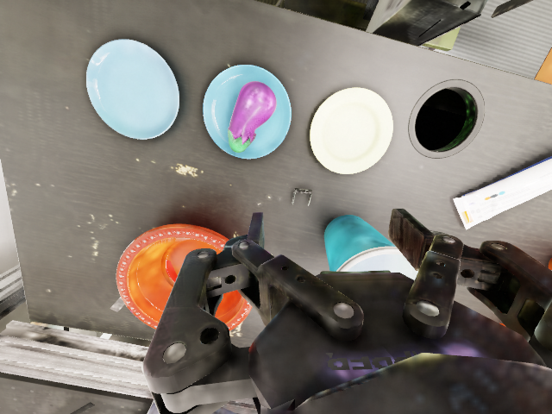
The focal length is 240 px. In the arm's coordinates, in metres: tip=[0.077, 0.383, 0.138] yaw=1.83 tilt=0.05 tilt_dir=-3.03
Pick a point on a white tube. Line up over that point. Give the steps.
White tube: pixel (508, 190)
Where the gripper would land: (302, 172)
Gap right in the picture ≈ 0.250 m
Gap up in the picture ≈ -0.025 m
Picture right, in the arm's axes = (cos(yaw), sin(yaw)) = (cos(1.83), sin(1.83)) = (-0.256, 0.967)
Picture up, in the arm's axes = (-sin(yaw), cos(yaw)) = (-0.967, -0.256)
Move = gap right × picture right + gap up × picture up = 0.250 × (-0.256, 0.967) + (-0.025) × (-0.967, -0.256) = (-0.040, 0.248) m
New position = tip + move = (0.077, 0.383) + (-0.040, 0.248) = (0.037, 0.631) m
Distance to move = √((-0.040)² + 0.248²) = 0.251 m
Lined up already (within 0.02 m)? 0.251 ≥ 0.02, so no
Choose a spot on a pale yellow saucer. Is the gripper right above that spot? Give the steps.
Pale yellow saucer: pixel (344, 122)
Where the gripper would land: (302, 172)
Gap right in the picture ≈ 0.049 m
Gap up in the picture ≈ 0.058 m
Picture right, in the arm's axes = (cos(yaw), sin(yaw)) = (cos(1.83), sin(1.83)) = (-0.256, 0.967)
Picture up, in the arm's axes = (-sin(yaw), cos(yaw)) = (-0.967, -0.256)
Move = gap right × picture right + gap up × picture up = 0.049 × (-0.256, 0.967) + 0.058 × (-0.967, -0.256) = (-0.069, 0.033) m
New position = tip + move = (0.077, 0.383) + (-0.069, 0.033) = (0.008, 0.416) m
Distance to move = √((-0.069)² + 0.033²) = 0.076 m
Lined up (within 0.02 m)? 0.076 ≥ 0.02, so no
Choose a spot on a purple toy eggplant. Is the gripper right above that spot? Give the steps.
Purple toy eggplant: pixel (243, 117)
Where the gripper would land: (302, 172)
Gap right in the picture ≈ -0.065 m
Gap up in the picture ≈ 0.069 m
Picture right, in the arm's axes = (cos(yaw), sin(yaw)) = (cos(1.83), sin(1.83)) = (-0.256, 0.967)
Picture up, in the arm's axes = (-sin(yaw), cos(yaw)) = (-0.967, -0.256)
Move = gap right × picture right + gap up × picture up = -0.065 × (-0.256, 0.967) + 0.069 × (-0.967, -0.256) = (-0.050, -0.081) m
New position = tip + move = (0.077, 0.383) + (-0.050, -0.081) = (0.027, 0.302) m
Distance to move = √((-0.050)² + (-0.081)²) = 0.095 m
Lined up (within 0.02 m)? 0.095 ≥ 0.02, so no
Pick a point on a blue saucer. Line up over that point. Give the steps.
Blue saucer: pixel (116, 83)
Where the gripper would land: (302, 172)
Gap right in the picture ≈ -0.206 m
Gap up in the picture ≈ 0.108 m
Picture right, in the arm's axes = (cos(yaw), sin(yaw)) = (cos(1.83), sin(1.83)) = (-0.256, 0.967)
Picture up, in the arm's axes = (-sin(yaw), cos(yaw)) = (-0.967, -0.256)
Move = gap right × picture right + gap up × picture up = -0.206 × (-0.256, 0.967) + 0.108 × (-0.967, -0.256) = (-0.052, -0.227) m
New position = tip + move = (0.077, 0.383) + (-0.052, -0.227) = (0.025, 0.156) m
Distance to move = √((-0.052)² + (-0.227)²) = 0.233 m
Lined up already (within 0.02 m)? 0.233 ≥ 0.02, so no
